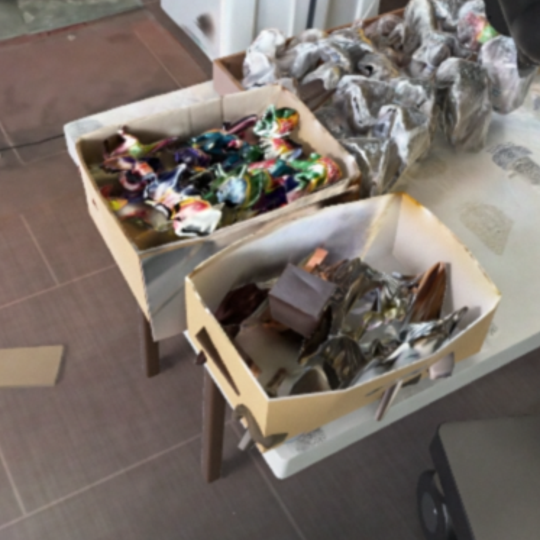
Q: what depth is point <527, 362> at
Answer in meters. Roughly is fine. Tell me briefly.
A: Looks like 2.1 m.
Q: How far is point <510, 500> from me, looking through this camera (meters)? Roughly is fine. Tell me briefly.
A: Its depth is about 1.5 m.
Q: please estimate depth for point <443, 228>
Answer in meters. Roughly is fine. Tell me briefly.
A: 1.1 m.
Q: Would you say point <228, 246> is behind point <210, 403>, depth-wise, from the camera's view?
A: no
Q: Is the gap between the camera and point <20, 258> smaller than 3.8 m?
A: yes
